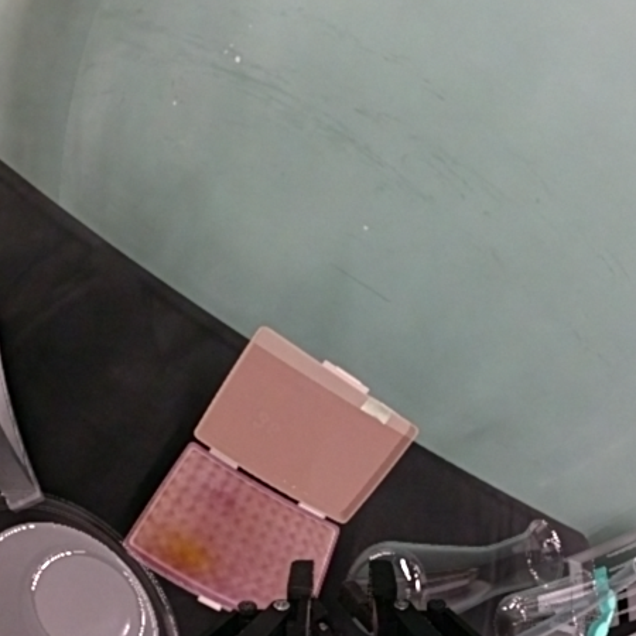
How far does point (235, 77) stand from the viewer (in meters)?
0.424

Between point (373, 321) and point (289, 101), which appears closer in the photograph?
point (289, 101)

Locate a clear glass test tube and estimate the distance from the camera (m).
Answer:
(616,580), 0.127 m

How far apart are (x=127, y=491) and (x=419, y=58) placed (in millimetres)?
550

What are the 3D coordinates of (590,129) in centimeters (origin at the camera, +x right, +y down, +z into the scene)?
(36.6, -27.2, 31.3)

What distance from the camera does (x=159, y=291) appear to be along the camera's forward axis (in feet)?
1.019

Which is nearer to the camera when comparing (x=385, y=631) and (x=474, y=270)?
(x=385, y=631)

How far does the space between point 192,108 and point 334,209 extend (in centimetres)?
29.9

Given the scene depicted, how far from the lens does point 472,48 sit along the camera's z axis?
0.316 meters

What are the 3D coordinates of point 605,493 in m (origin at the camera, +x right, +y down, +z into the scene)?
(0.894, 0.533, 0.684)

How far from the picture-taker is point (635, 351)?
1.476ft

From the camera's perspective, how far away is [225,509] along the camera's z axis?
164 mm

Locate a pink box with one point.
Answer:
[338, 428]

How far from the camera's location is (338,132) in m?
0.439

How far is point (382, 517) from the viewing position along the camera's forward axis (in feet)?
0.844

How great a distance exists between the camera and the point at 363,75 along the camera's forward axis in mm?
382

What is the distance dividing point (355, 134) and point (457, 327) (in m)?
0.357

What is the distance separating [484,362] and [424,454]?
0.320m

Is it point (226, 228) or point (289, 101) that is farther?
point (226, 228)
